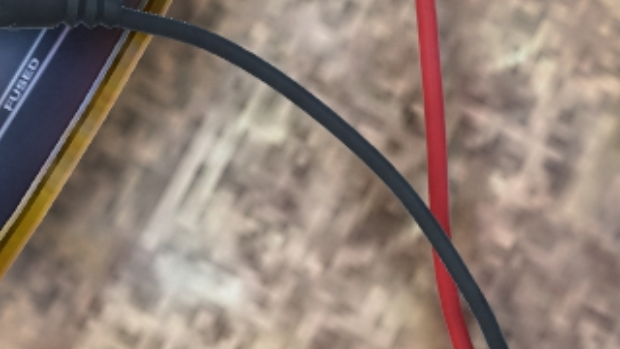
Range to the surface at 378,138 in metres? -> 0.168
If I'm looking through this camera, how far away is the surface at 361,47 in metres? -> 0.170
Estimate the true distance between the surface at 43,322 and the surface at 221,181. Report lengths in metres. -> 0.039
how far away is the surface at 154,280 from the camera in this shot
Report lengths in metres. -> 0.166
